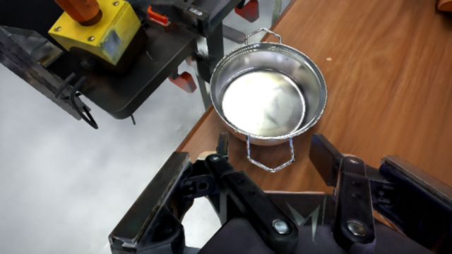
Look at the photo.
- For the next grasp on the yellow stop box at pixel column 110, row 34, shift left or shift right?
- Left
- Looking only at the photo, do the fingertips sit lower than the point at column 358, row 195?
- No
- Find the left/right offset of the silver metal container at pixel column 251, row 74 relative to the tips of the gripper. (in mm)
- Left 9 mm
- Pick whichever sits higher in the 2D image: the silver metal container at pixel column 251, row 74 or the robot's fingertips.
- The silver metal container at pixel column 251, row 74
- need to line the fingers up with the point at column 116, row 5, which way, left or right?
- Left
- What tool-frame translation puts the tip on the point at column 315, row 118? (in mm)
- Right 38 mm / up 17 mm / forward 7 mm
